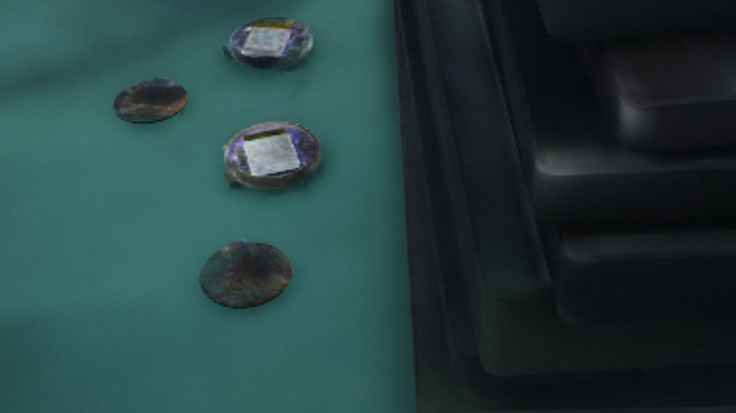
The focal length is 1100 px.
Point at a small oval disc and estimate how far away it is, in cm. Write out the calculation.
Location: (277, 141)
Opposite edges: (224, 155), (320, 155)
Span in the image = 320 - 224 = 96 px
True span ≈ 4.6 cm
Distance from the camera = focal length * true span / span in the image = 1100 * 4.6 / 96 = 52.7 cm
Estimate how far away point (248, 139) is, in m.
0.524
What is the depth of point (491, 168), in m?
0.370
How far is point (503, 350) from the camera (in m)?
0.335
